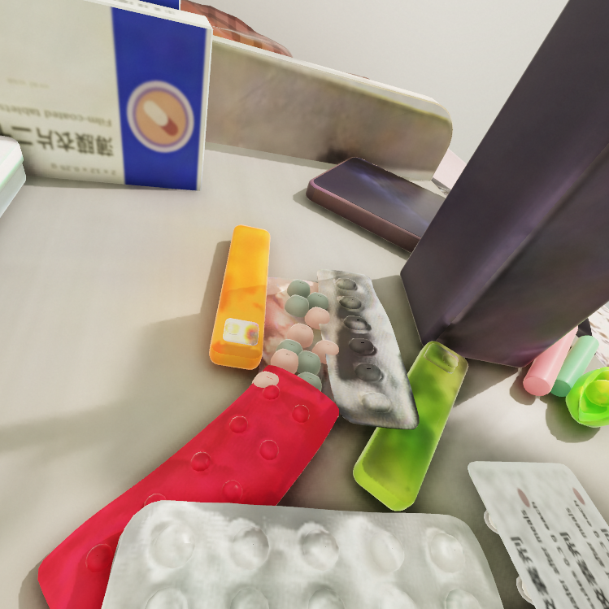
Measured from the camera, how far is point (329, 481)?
0.105 m

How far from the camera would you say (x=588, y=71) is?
110 mm

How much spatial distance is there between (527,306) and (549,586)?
8.8 cm

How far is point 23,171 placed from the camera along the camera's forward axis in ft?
0.536

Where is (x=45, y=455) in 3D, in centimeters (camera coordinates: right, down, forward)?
(-6.9, 4.0, 8.6)

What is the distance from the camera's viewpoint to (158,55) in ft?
0.527

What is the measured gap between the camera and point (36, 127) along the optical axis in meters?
0.161

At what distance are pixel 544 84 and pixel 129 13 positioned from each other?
6.15 inches

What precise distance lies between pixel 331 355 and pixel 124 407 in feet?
0.233

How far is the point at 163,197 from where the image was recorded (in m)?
0.191

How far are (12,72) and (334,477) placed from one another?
0.670 feet

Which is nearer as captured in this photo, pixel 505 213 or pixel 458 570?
pixel 458 570

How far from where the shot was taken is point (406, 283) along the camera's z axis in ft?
0.609

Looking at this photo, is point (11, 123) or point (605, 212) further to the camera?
point (11, 123)

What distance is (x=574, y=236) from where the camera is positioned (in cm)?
12.0

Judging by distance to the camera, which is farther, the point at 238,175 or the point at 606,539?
the point at 238,175

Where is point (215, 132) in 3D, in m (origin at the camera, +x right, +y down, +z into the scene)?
(-0.065, -0.120, 0.255)
